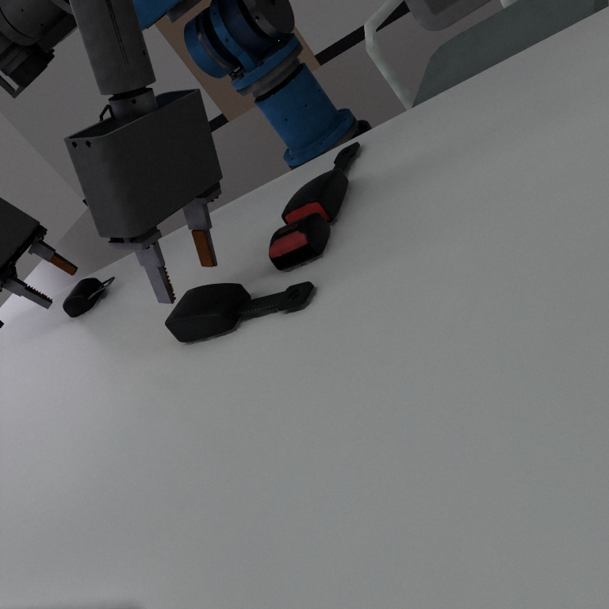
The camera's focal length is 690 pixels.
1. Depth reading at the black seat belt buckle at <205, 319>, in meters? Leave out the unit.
0.624
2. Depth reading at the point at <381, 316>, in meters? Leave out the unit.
0.492
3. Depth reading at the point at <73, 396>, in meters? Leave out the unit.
0.754
